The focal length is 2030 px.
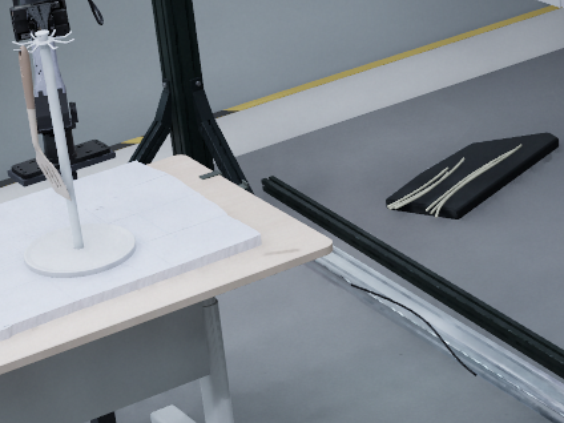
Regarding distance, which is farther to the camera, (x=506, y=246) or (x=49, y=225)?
(x=506, y=246)

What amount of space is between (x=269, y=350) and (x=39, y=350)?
132.5 cm

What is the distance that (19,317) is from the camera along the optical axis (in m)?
3.530

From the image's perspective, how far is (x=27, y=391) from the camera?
3.785 m

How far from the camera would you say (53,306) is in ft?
11.662

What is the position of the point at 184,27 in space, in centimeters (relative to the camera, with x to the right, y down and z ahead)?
(-25.4, -47.8, 526.8)

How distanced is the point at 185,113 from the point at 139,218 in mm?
1510

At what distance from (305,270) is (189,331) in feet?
3.860

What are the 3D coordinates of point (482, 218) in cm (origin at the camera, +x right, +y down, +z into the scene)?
(51.8, 1.9, 526.1)

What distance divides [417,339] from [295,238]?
1.005 metres

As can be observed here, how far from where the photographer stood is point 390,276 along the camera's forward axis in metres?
5.010

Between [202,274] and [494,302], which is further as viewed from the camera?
[494,302]

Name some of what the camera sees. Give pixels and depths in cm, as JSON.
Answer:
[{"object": "slotted spatula", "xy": [28, 89], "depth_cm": 358.5}, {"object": "white utensil stand", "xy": [87, 241], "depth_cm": 376.5}]

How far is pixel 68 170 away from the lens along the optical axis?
12.062 feet

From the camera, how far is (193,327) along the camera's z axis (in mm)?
3943

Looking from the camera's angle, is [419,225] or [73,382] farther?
[419,225]

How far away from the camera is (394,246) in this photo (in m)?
5.163

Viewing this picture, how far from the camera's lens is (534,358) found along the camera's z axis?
14.860 ft
